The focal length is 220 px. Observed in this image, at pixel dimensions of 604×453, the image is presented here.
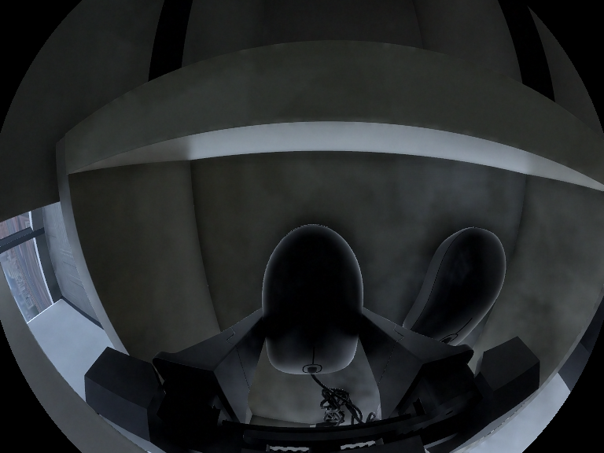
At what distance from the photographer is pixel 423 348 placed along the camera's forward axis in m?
0.068

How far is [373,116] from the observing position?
31 millimetres

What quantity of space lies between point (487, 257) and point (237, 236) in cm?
16.2

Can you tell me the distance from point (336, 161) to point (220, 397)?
130mm

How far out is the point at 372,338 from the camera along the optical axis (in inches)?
3.98

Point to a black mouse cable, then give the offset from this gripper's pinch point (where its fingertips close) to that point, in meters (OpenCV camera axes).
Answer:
(328, 398), offset (0.015, 0.098, 0.019)

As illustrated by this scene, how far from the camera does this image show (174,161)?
115mm

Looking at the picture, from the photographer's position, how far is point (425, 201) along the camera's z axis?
0.118 metres

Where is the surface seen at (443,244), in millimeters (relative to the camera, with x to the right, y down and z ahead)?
(91, 11, 119)

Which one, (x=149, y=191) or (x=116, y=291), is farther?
(x=149, y=191)

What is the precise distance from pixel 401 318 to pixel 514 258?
108 millimetres

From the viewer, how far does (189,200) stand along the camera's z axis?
0.135 meters

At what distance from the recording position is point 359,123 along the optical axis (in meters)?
0.033

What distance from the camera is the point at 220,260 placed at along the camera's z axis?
0.149 meters

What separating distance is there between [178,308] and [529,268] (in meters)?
0.249

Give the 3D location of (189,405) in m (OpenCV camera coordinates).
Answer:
(-0.044, 0.070, 0.056)

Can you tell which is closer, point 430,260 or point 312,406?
point 430,260

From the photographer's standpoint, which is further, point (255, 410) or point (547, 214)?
point (255, 410)
